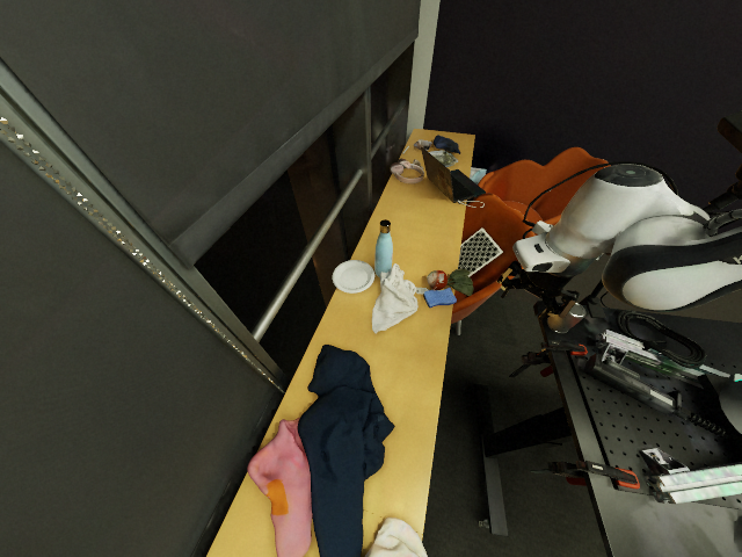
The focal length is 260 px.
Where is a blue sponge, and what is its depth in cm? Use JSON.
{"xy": [439, 295], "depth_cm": 97.9}
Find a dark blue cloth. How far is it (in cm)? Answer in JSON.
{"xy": [346, 460], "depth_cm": 64.3}
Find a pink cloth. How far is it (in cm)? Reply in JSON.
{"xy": [269, 474], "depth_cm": 64.6}
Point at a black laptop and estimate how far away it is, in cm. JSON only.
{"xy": [458, 181], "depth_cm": 147.7}
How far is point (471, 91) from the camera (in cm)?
171.9
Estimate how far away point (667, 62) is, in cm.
137.8
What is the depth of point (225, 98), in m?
0.414
